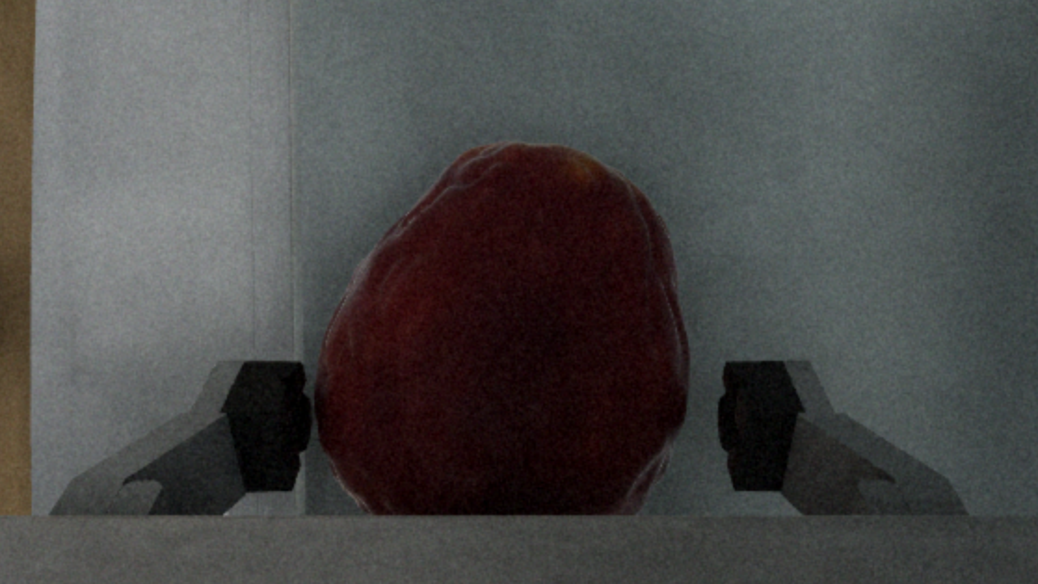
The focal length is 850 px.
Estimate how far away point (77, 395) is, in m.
0.225
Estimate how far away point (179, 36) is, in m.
0.225
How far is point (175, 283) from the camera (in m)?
0.229
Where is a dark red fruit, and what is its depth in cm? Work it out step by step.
Position in the image: (544, 246)
Opposite edges: (325, 328), (685, 328)
Size in the image = 685 - 325 = 360 px
True size: about 6.4 cm
Depth = focal length * true size / size in the image = 850 * 6.4 / 360 = 15.1 cm
